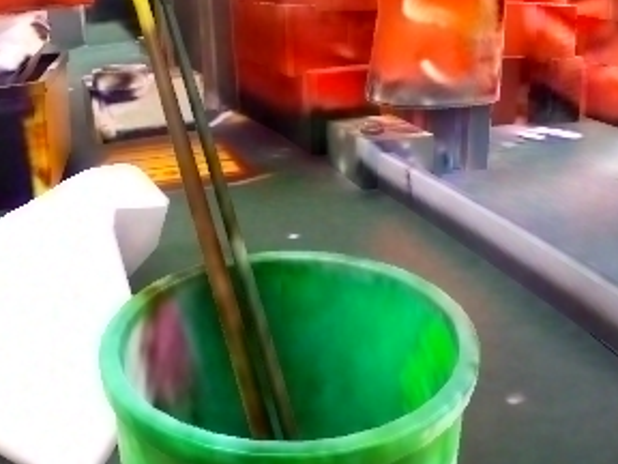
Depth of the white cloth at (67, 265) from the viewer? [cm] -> 21.4 cm
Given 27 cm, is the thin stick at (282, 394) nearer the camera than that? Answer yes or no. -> yes
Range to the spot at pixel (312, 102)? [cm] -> 42.0 cm
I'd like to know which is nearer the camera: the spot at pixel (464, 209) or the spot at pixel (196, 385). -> the spot at pixel (196, 385)
